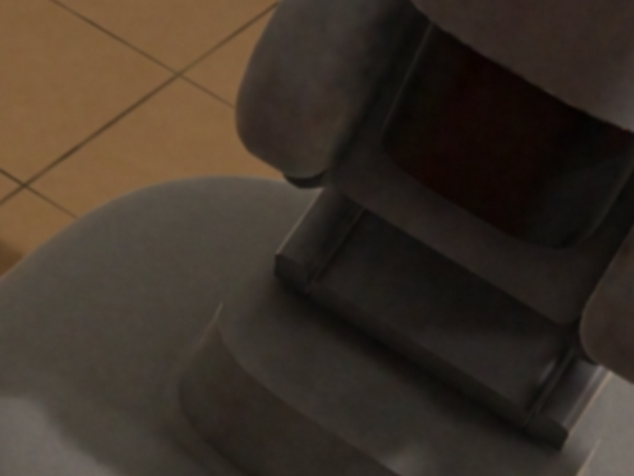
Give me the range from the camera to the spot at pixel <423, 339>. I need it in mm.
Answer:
approx. 1244 millimeters
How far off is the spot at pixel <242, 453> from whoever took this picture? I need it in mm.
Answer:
approx. 1232 millimeters
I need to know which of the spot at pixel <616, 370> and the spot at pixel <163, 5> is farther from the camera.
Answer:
the spot at pixel <163, 5>
